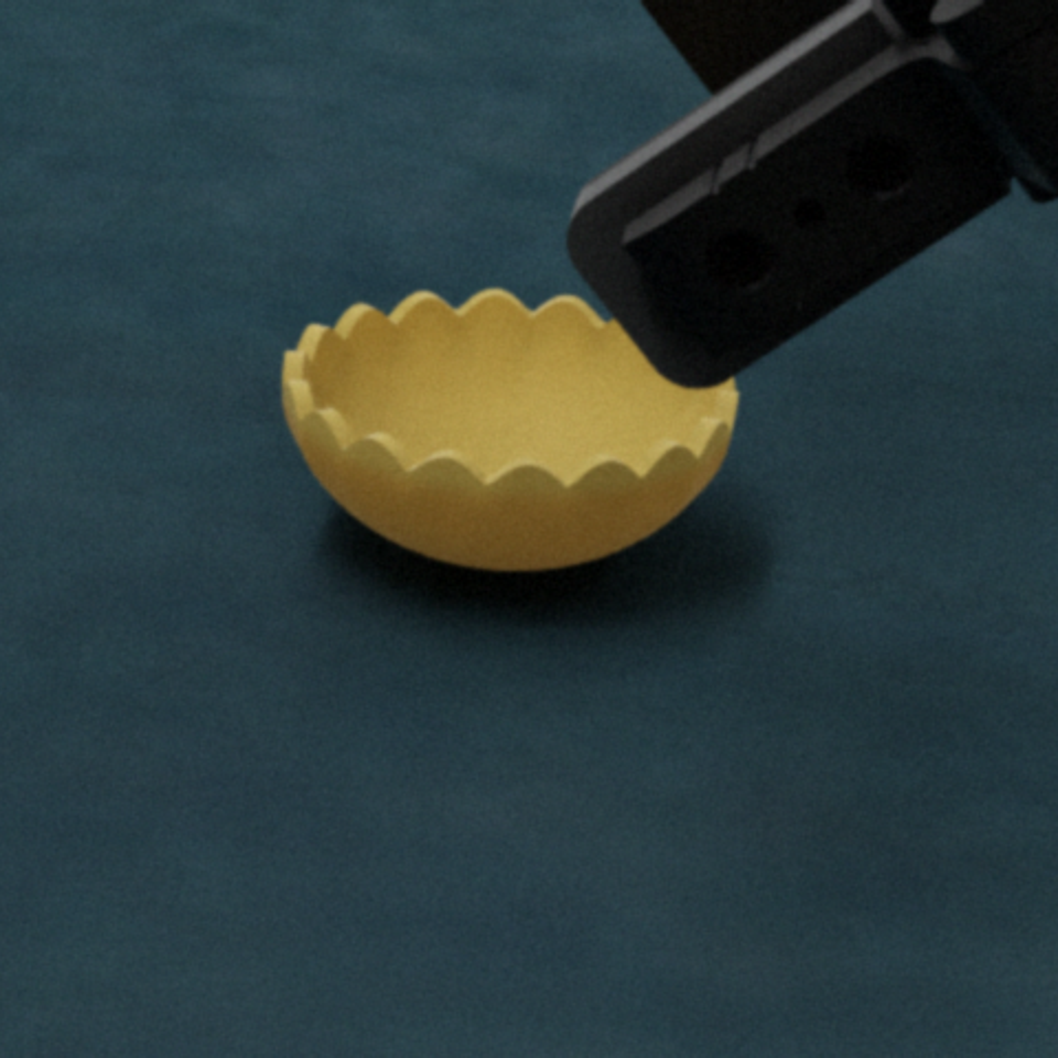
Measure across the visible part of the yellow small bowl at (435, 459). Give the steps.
Real size ≈ 4.5 cm
Edge pixels: (291, 429), (731, 429)
Size in pixels = 731 − 291 = 440 px
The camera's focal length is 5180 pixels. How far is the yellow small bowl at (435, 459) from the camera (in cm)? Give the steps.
Depth = focal length × real size / size in pixels = 5180 × 4.5 / 440 = 53.0 cm
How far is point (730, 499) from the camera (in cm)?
56.2
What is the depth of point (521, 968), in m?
0.47
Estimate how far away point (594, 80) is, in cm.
68.5
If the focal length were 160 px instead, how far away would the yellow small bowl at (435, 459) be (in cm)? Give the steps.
Depth = focal length × real size / size in pixels = 160 × 4.5 / 440 = 1.6 cm
